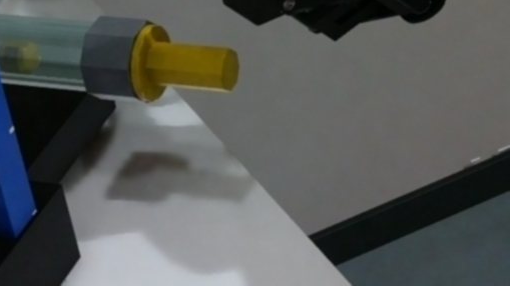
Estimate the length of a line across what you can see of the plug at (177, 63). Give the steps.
Real size ≈ 3.9 cm
Endpoints: (131, 63), (239, 63)
Apparent size = 239 − 131 = 108 px
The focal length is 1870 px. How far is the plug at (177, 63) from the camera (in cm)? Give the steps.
Distance = focal length × real size / apparent size = 1870 × 3.9 / 108 = 67.5 cm
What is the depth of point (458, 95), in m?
1.641
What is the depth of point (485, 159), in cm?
168.3
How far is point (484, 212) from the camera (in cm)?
168.0
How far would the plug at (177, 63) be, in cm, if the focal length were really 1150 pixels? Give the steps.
Distance = focal length × real size / apparent size = 1150 × 3.9 / 108 = 41.5 cm
